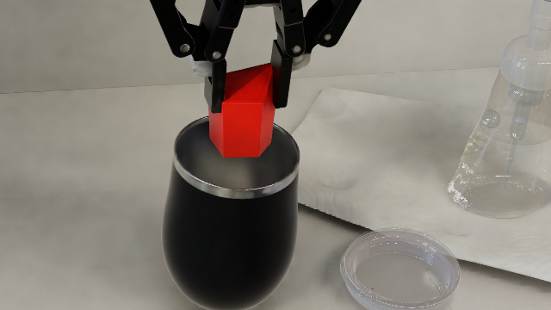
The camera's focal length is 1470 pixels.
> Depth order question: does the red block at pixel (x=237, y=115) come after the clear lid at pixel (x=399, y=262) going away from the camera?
No.
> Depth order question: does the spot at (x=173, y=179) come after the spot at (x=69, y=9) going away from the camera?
No.
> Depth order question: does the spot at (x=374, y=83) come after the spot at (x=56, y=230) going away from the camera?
Yes.
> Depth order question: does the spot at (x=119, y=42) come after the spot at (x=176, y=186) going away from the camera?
Yes.
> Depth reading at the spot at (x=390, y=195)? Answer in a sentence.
The estimated depth of the spot at (x=390, y=195) from the camera is 105.9 cm.
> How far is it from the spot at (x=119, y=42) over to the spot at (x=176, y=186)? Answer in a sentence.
The distance separating the spot at (x=119, y=42) and the spot at (x=176, y=186) is roughly 25.7 cm.
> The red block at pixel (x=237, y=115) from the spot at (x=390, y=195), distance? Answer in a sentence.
The distance of the red block at pixel (x=237, y=115) from the spot at (x=390, y=195) is about 22.2 cm.
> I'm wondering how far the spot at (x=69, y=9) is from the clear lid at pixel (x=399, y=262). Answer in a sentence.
A string stretched from the clear lid at pixel (x=399, y=262) to the spot at (x=69, y=9) would measure 31.7 cm.
